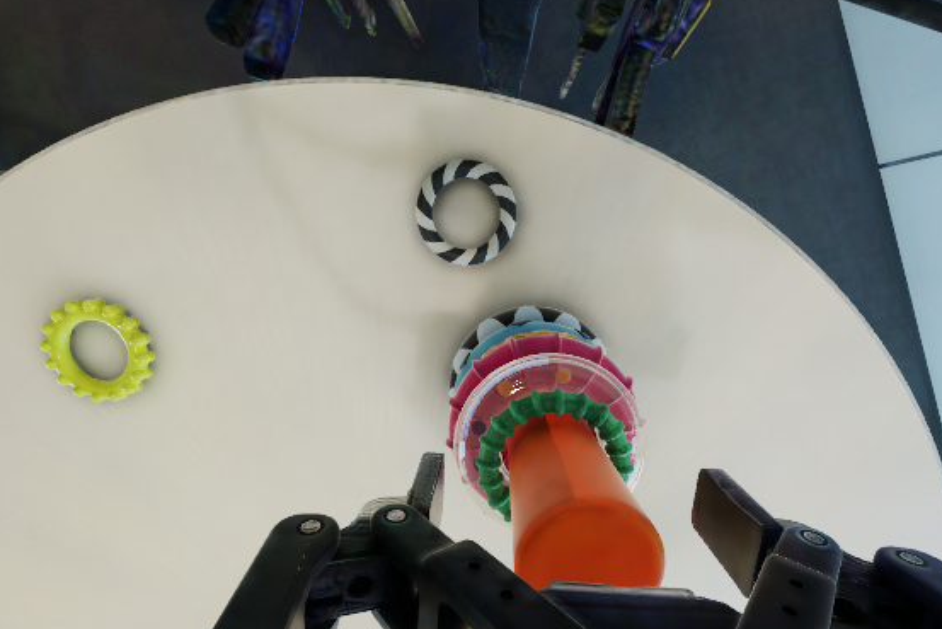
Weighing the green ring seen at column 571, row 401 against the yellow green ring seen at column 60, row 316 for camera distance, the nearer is the green ring.
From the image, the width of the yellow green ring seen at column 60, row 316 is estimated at 6.1 centimetres.
